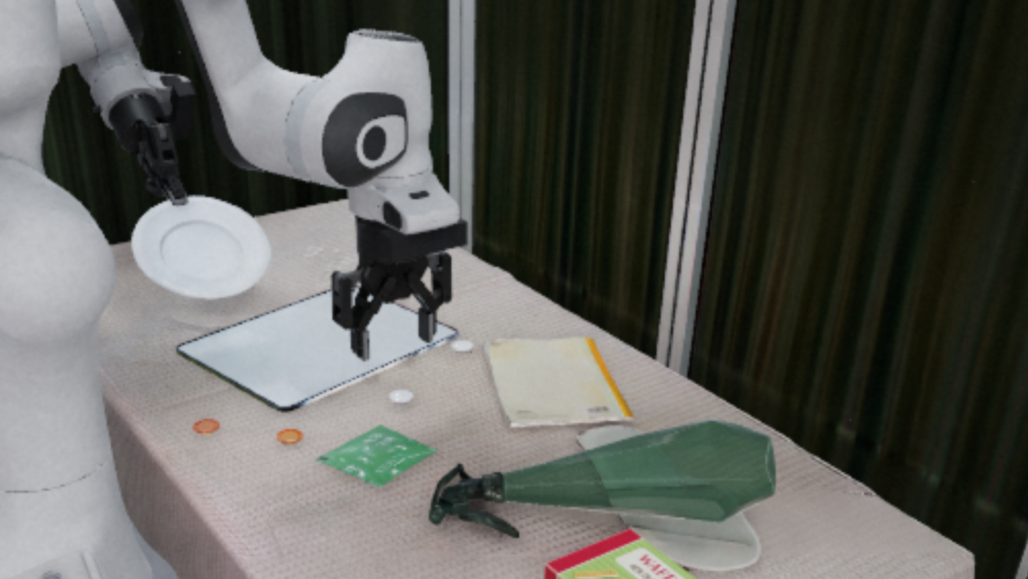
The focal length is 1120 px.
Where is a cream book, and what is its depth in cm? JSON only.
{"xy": [530, 389], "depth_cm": 135.6}
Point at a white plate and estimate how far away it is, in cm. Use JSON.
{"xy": [173, 239], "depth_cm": 153.3}
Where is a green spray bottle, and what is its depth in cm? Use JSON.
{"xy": [721, 489], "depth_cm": 107.1}
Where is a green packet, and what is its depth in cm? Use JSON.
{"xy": [376, 460], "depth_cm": 121.1}
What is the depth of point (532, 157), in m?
1.847
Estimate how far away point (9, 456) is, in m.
0.862
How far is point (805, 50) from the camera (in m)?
1.383
